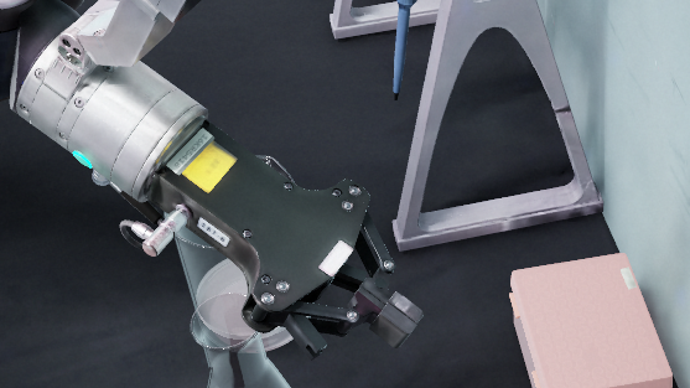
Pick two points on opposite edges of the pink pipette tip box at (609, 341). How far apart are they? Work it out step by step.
True size: about 9.2 cm
Opposite edges: (526, 365), (655, 328)
Apparent size = sqrt((655 - 526)^2 + (365 - 328)^2) = 134 px
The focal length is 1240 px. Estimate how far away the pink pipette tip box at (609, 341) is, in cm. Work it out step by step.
Depth = focal length * true size / apparent size = 1240 * 9.2 / 134 = 85.1 cm
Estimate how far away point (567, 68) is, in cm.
101.2
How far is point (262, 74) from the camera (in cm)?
113.0
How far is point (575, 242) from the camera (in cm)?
96.3
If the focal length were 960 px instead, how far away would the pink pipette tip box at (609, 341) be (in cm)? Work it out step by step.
Depth = focal length * true size / apparent size = 960 * 9.2 / 134 = 65.9 cm
